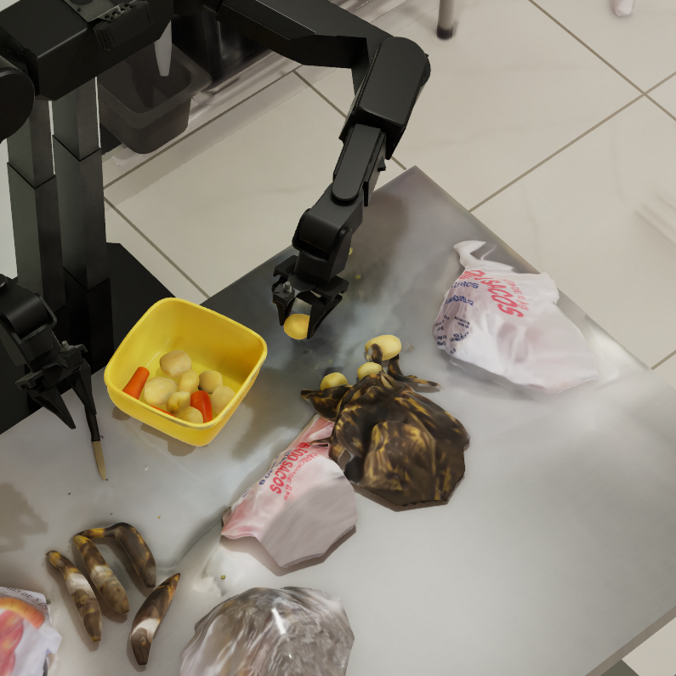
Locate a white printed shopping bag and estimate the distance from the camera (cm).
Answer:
(531, 344), 458.8 cm

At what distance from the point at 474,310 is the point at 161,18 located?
662 mm

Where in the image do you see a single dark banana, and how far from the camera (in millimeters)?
(141, 628), 4288 millimeters

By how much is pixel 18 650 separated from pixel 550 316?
3.298 ft

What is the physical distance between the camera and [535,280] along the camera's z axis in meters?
4.679

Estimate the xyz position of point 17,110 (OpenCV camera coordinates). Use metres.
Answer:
(-0.481, -0.342, 4.415)

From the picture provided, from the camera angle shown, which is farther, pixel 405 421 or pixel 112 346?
pixel 112 346

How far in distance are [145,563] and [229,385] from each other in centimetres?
36.9

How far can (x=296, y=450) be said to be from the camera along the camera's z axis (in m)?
4.464

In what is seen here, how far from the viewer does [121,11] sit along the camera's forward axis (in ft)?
14.428

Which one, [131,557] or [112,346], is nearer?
[131,557]

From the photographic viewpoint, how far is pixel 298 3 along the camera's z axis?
179.76 inches

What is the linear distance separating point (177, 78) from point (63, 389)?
83.7 cm

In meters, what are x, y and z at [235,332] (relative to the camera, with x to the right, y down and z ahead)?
(-0.158, -0.008, 4.563)

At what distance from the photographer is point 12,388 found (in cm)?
544.8

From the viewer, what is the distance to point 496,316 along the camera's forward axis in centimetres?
458.0

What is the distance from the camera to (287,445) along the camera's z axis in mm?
4515

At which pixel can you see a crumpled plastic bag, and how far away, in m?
(271, 674), 4.216 m

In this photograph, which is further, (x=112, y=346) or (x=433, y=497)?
(x=112, y=346)

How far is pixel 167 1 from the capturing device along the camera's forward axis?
4520mm
